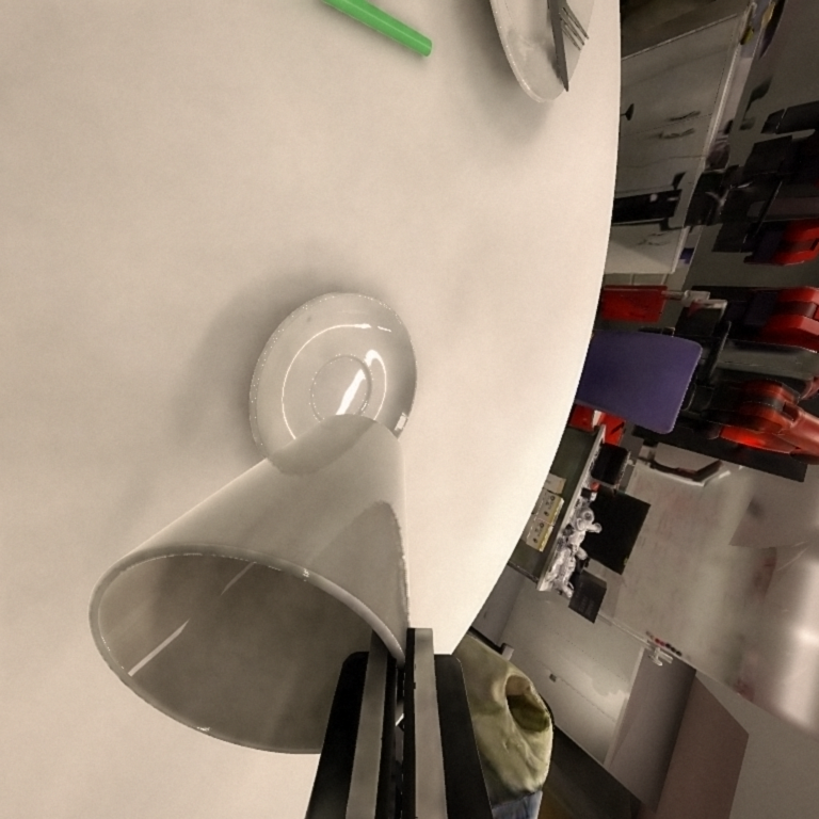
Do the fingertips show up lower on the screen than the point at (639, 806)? no
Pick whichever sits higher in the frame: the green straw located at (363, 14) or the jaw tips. the green straw located at (363, 14)
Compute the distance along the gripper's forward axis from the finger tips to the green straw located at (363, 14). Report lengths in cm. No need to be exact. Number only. 12
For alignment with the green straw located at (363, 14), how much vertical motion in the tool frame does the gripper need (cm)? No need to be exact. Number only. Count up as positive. 28
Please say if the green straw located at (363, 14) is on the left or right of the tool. left
